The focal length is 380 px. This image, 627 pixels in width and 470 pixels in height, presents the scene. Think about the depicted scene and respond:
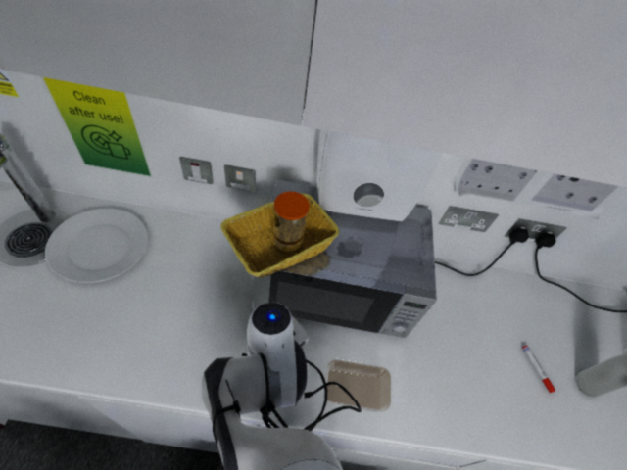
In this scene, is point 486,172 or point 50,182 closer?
point 486,172

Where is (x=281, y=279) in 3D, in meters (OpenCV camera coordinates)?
(-0.076, 0.106, 0.906)

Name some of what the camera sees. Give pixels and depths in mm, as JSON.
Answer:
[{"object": "white plate", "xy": [85, 235], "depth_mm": 1153}, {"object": "steel water bottle", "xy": [624, 376], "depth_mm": 933}]

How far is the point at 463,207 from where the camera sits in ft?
3.52

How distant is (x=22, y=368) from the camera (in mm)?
923

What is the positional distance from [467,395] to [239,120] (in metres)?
0.93

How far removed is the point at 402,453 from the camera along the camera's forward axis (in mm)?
1053

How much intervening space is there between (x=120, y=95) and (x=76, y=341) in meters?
0.62

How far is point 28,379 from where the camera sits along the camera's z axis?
2.989 feet

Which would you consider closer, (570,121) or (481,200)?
(570,121)

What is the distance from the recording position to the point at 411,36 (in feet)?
1.50

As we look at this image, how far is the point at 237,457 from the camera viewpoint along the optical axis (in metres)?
0.48

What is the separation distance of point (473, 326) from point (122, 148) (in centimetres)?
113.6

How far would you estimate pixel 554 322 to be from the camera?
46.49 inches

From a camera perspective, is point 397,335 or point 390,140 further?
point 397,335

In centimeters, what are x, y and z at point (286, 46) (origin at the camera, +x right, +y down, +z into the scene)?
(-3.4, -24.0, 48.6)

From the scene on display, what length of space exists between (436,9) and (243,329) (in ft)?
2.85

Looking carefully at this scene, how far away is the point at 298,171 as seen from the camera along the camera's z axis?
1047mm
